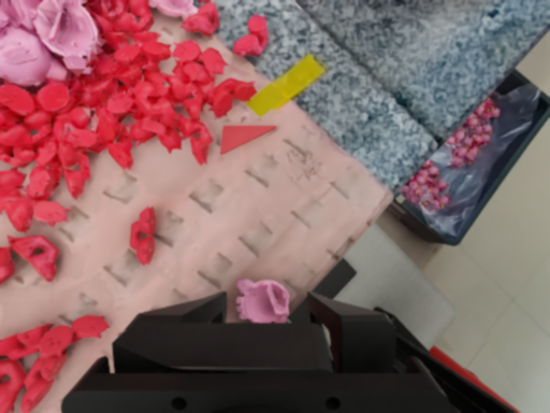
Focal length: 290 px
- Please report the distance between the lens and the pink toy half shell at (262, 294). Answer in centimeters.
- That's 18.1 cm.
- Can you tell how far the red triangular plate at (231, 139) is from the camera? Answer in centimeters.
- The red triangular plate at (231, 139) sits about 18.9 cm away.
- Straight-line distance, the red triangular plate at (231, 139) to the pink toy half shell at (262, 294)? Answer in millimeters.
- The distance is about 102 mm.
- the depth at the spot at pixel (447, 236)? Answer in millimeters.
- 833 mm or so.
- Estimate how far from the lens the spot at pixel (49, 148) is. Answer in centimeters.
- 16.6 cm from the camera.
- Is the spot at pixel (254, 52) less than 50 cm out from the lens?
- Yes
